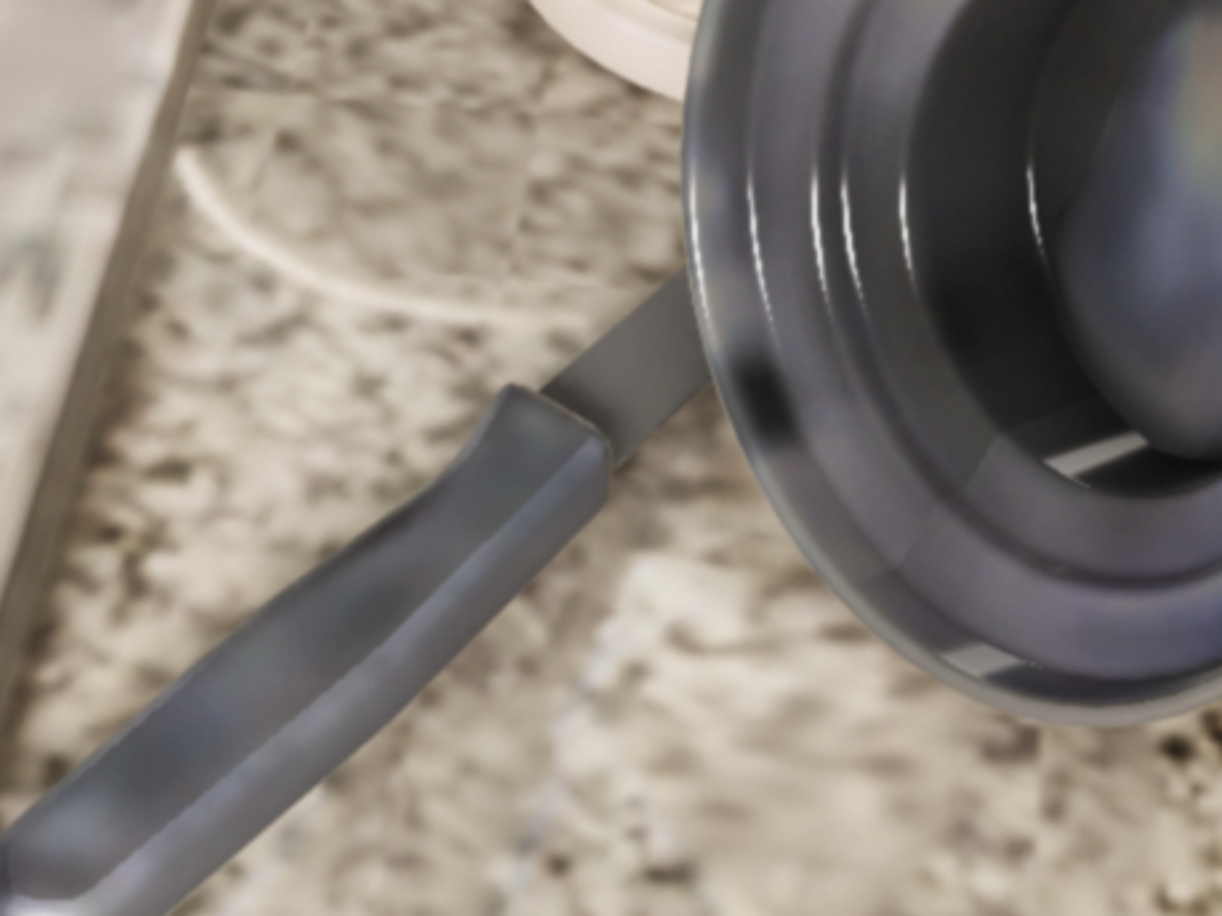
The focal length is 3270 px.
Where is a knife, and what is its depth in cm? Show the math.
Position in the image: (158, 810)
Edge pixels: (309, 572), (417, 694)
Size in the image = sqrt((417 - 309)**2 + (694 - 572)**2) = 163 px
Real size ~ 1.8 cm
Depth = focal length * real size / size in the image = 3270 * 1.8 / 163 = 36.1 cm
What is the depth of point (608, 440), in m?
0.38
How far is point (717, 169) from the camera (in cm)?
36.6
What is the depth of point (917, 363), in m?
0.36
